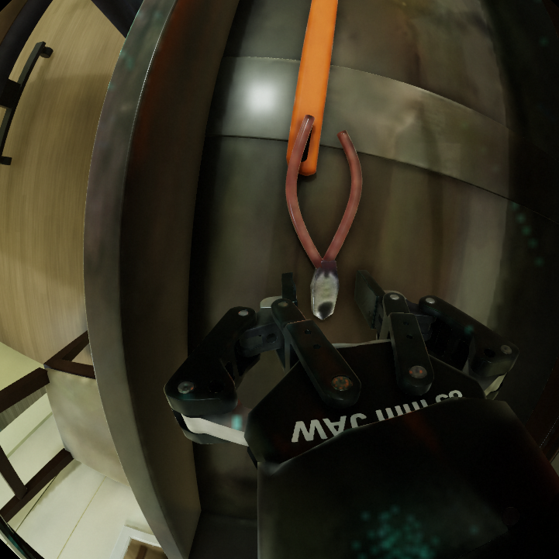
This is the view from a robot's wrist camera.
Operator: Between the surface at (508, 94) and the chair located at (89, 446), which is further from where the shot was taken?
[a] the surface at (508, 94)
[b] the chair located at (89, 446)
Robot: b
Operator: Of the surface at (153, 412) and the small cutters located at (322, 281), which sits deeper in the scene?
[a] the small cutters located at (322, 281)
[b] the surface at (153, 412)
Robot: a
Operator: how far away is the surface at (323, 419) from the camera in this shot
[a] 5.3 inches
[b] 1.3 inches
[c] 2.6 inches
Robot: c
